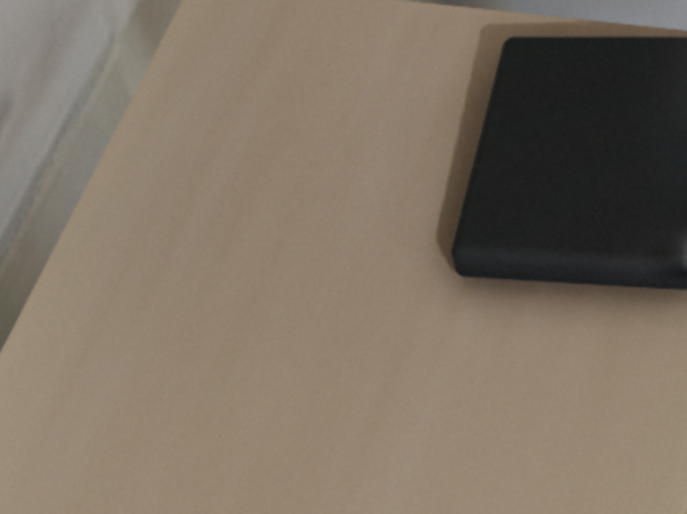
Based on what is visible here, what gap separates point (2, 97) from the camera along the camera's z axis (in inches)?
36.16

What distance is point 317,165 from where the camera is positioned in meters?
0.876

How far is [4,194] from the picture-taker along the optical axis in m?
0.930

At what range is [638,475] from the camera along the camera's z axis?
2.496 feet

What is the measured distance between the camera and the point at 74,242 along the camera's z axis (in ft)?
2.862

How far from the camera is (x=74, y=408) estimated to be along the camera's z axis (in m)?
0.821

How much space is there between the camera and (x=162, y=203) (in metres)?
0.877

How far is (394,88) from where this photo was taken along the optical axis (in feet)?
2.938

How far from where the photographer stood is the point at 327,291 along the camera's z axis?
83.5 centimetres
